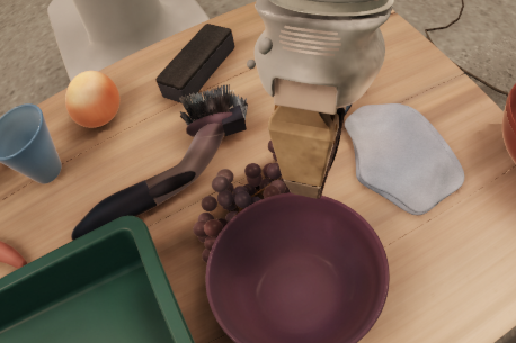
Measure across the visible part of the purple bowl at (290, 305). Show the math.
Actual size: about 15.7 cm
Opposite edges: (206, 270), (388, 288)
Size in the image = sqrt((388 - 206)^2 + (288 - 270)^2) = 183 px
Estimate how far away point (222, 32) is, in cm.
56.6
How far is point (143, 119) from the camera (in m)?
0.551
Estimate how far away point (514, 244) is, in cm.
42.7
